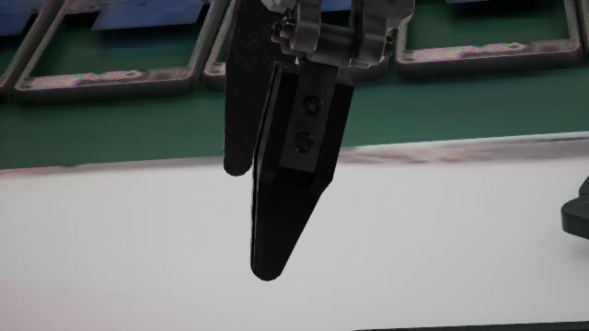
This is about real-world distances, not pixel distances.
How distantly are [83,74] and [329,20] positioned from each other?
128 mm

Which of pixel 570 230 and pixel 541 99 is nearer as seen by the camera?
pixel 570 230

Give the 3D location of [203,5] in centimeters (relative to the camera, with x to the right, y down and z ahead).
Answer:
(-4.2, -7.4, 107.8)

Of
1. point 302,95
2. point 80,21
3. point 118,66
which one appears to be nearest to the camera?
point 302,95

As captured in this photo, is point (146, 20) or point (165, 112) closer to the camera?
point (165, 112)

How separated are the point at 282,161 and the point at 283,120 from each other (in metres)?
0.01

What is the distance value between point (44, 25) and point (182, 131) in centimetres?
17.4

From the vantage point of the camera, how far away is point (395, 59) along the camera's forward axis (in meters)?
0.97

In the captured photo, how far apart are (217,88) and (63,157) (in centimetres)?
8.8

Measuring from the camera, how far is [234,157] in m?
0.71

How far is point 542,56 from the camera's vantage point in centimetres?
95.3

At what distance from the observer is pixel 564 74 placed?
949 millimetres

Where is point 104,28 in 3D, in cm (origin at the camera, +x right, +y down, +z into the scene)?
(-8.5, -6.2, 105.4)

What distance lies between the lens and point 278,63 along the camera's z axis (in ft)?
2.01

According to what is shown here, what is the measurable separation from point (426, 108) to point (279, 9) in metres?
0.33

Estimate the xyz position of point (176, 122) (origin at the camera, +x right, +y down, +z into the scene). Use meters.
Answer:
(-0.047, -0.017, 0.938)

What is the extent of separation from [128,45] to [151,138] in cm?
13.6

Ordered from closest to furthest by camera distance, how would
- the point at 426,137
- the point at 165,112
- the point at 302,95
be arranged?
the point at 302,95 < the point at 426,137 < the point at 165,112

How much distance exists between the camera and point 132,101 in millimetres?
970

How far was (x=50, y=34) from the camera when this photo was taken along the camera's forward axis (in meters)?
1.05

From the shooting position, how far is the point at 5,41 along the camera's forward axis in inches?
42.34

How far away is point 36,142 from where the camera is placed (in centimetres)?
93.0

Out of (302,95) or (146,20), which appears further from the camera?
(146,20)
